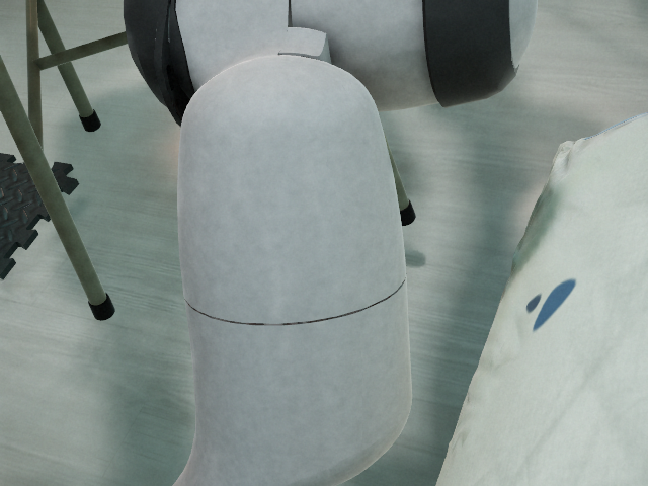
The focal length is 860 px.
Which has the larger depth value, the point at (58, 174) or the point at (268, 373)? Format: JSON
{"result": "point at (58, 174)"}
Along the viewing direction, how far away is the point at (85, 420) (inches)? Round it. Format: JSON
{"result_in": 40}
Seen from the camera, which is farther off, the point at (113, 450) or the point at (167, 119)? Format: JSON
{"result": "point at (167, 119)"}
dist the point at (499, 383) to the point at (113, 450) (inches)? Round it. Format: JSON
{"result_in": 26}
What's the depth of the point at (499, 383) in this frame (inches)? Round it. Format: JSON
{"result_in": 17}
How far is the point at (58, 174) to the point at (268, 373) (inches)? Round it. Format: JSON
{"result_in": 41}
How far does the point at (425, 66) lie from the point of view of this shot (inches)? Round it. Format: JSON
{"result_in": 16}
